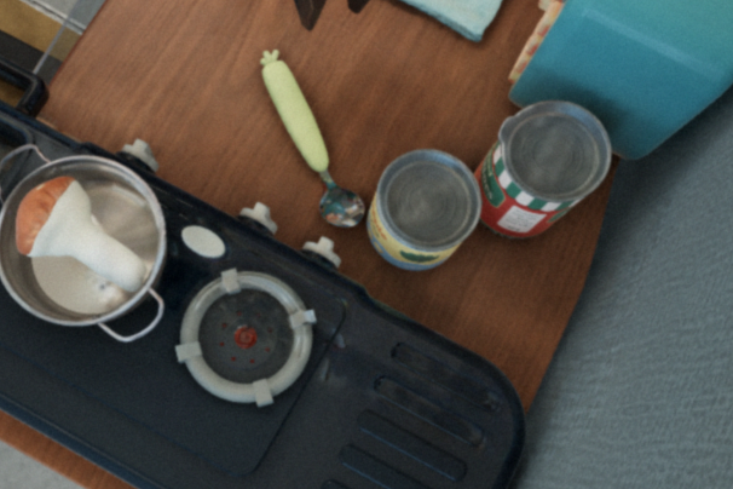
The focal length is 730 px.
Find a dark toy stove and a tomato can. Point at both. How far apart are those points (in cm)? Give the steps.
Dark toy stove: pixel (295, 396), depth ≈ 44.0 cm
Tomato can: pixel (546, 154), depth ≈ 44.6 cm
Difference in the image plane ≈ 21.1 cm
Depth difference = 44.6 - 44.0 = 0.6 cm
Distance = √(difference in the image plane² + depth difference²) = √(21.1² + 0.6²) = 21.1 cm
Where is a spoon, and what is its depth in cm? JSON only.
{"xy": [310, 142], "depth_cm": 51.2}
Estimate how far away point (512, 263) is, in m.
0.510
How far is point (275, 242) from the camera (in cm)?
46.6
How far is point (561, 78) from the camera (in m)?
0.453
